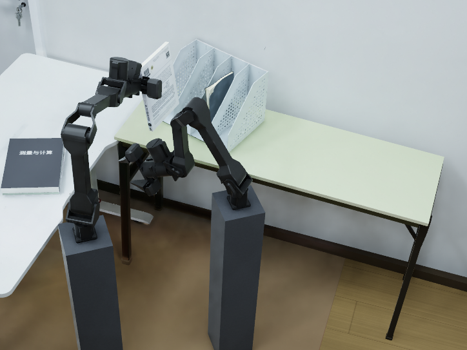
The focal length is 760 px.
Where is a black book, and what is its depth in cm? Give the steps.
Location: (38, 162)
Edge pixels: (5, 165), (62, 165)
Span in the image = 62 − 5 = 57 px
Actual span ≈ 18.7 cm
Depth = focal length × actual span ÷ span in the image = 760 × 18.7 ÷ 57 = 249.3 cm
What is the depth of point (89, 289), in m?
2.44
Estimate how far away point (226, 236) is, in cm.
254.2
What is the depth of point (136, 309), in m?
3.15
